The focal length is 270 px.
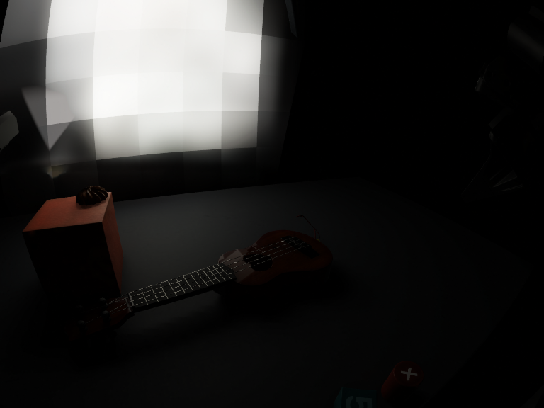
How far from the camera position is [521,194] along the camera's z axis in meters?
0.503

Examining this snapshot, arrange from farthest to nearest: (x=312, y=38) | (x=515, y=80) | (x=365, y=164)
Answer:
(x=312, y=38) > (x=365, y=164) > (x=515, y=80)

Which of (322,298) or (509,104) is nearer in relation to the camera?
(509,104)

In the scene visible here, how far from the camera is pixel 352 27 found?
0.978m

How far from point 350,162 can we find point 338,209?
611 mm

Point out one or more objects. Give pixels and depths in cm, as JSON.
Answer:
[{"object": "orange brown guitar", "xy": [310, 267], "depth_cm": 32.5}, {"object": "red cylinder", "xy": [408, 373], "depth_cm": 17.4}, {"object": "swirl cookie", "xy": [87, 200], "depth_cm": 28.2}, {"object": "orange block", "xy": [66, 229], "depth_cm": 23.1}]

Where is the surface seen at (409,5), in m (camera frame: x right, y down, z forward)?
(0.485, -0.703, 0.702)

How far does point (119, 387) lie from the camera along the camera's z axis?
17.5 centimetres

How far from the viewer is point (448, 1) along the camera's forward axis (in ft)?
1.853

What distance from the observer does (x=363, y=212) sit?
576 millimetres

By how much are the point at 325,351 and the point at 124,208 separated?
1.575 ft

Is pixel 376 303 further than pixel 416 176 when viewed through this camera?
No

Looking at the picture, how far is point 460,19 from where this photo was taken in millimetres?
560

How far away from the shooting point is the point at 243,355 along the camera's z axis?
0.755 feet

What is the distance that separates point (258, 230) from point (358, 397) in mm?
338

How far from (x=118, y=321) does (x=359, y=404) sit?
0.221 metres

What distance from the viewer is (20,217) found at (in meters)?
0.432

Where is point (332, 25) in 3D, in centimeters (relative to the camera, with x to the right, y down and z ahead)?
(28.5, -83.8, 107.6)
